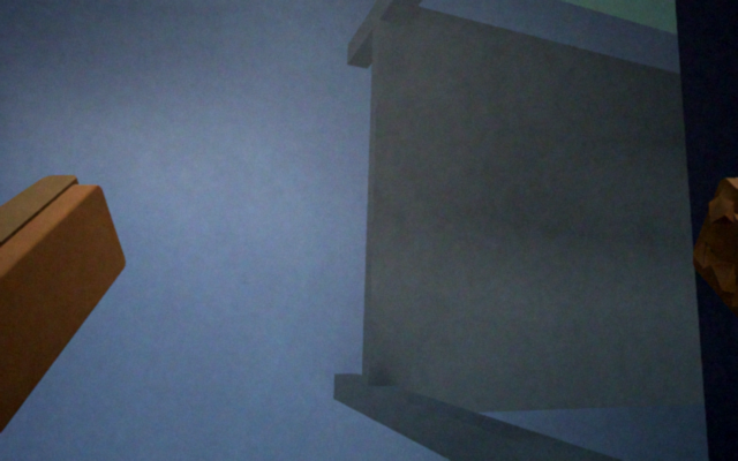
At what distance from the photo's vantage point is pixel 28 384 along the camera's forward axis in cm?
5.1

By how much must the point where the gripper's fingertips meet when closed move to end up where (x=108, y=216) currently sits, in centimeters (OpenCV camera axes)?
(-3.6, -0.1, 0.0)

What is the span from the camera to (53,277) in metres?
0.05

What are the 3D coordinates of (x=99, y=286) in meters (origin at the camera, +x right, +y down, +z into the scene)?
(-0.032, 0.007, 0.063)

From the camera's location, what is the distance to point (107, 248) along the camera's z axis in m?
0.07

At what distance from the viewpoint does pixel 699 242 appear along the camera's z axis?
2.54 inches

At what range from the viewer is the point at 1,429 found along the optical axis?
0.155 ft

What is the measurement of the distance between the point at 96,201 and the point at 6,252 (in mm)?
14

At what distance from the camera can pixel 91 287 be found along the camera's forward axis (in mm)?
61

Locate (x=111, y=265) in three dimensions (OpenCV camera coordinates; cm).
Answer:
(-3.2, 0.4, 6.6)

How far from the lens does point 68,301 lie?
0.06 m

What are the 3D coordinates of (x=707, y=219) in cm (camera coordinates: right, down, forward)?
(4.1, -0.1, 6.3)

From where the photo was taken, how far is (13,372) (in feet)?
0.16

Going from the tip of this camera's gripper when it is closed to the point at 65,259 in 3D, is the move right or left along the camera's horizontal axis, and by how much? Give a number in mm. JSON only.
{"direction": "left", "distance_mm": 36}

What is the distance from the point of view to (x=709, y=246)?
0.06 metres

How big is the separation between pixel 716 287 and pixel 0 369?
75mm

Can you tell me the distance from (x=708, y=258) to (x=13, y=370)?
0.245 ft

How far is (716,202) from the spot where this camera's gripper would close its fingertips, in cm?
3.7
